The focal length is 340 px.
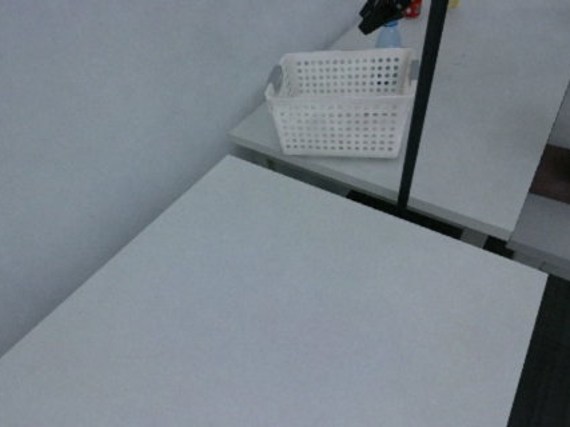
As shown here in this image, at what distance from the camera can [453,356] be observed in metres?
0.424

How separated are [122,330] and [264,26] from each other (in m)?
0.693

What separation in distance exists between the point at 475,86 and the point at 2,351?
3.519 feet

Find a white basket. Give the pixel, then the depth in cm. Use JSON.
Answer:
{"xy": [343, 132], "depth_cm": 64.5}

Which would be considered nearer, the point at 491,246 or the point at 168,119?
the point at 168,119

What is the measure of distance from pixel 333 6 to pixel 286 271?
32.43 inches

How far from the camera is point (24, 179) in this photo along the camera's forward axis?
1.631 ft

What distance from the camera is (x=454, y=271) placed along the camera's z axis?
1.635 ft

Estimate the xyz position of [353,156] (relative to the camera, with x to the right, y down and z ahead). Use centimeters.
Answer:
(13.5, -11.4, 69.1)

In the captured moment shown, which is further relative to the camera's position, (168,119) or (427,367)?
(168,119)

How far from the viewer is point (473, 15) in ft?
3.437

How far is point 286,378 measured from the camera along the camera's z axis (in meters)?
0.432

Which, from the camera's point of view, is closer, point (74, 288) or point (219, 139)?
point (74, 288)

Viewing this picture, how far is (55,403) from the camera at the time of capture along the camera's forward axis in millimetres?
449

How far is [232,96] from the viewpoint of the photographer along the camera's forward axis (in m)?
0.785

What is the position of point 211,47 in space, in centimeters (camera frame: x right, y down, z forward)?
(-14.8, -33.3, 68.7)

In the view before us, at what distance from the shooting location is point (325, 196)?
2.070 feet

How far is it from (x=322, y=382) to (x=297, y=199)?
1.038ft
